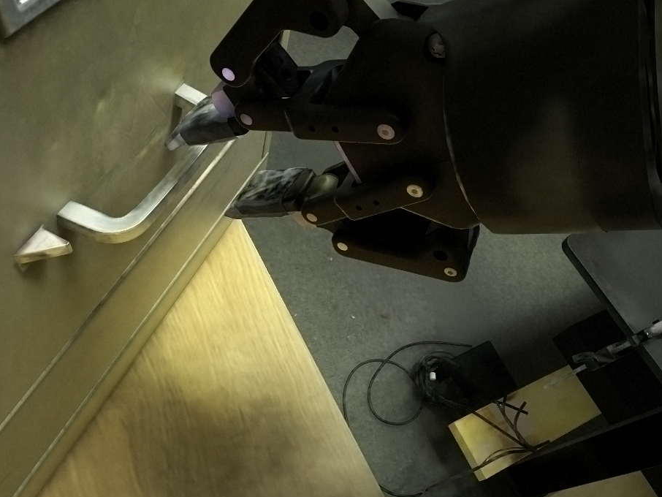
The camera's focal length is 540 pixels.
The point at (x=9, y=67) is less than 40 cm from camera, true? yes
The point at (x=189, y=348) is less than 20 cm from camera, true? no
The point at (x=527, y=183) is less than 30 cm from camera, true? yes
